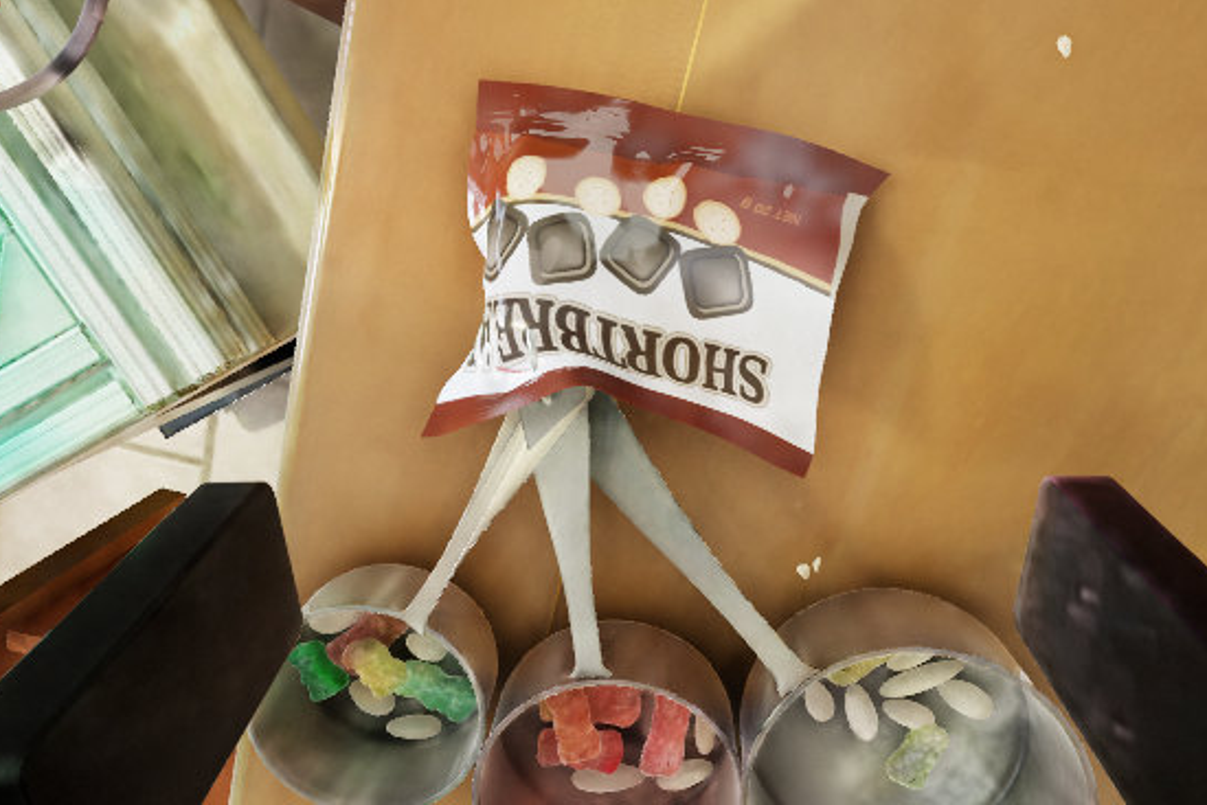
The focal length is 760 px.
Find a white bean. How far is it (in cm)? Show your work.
Pixel: (971, 705)
Endpoints: (938, 684), (991, 711)
Apparent size = sqrt((991 - 938)^2 + (711 - 684)^2) = 59 px
Real size: about 1.6 cm
Distance from the camera = focal length * real size / apparent size = 760 * 1.6 / 59 = 20.6 cm
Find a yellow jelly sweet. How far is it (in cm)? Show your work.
Pixel: (363, 659)
Endpoints: (353, 642), (399, 688)
Apparent size = sqrt((399 - 353)^2 + (688 - 642)^2) = 65 px
Real size: about 1.9 cm
Distance from the camera = focal length * real size / apparent size = 760 * 1.9 / 65 = 22.2 cm
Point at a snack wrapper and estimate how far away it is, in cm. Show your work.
Pixel: (641, 288)
Endpoints: (485, 261), (831, 317)
Apparent size = sqrt((831 - 485)^2 + (317 - 261)^2) = 351 px
Real size: about 8.0 cm
Distance from the camera = focal length * real size / apparent size = 760 * 8.0 / 351 = 17.3 cm
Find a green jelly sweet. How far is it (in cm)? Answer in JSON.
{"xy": [424, 683], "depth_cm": 21.4}
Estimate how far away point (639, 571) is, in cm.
21.7
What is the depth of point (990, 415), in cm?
20.6
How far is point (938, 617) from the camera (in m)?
0.198
